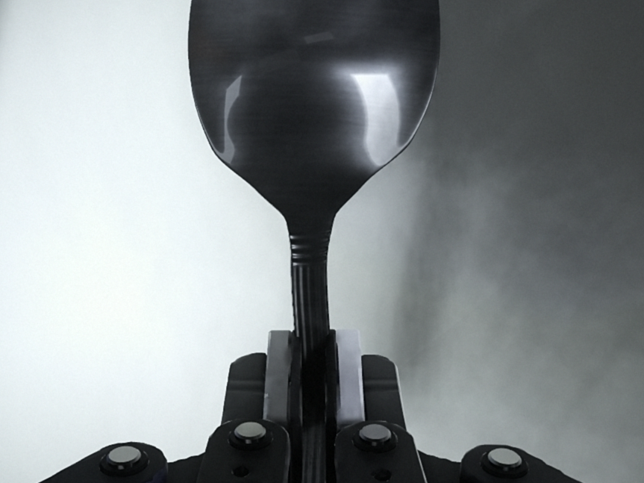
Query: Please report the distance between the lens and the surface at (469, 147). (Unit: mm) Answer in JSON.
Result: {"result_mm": 271}
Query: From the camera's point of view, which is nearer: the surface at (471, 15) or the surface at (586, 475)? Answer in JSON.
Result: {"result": "surface at (471, 15)"}
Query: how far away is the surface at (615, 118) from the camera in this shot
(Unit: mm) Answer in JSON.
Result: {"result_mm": 269}
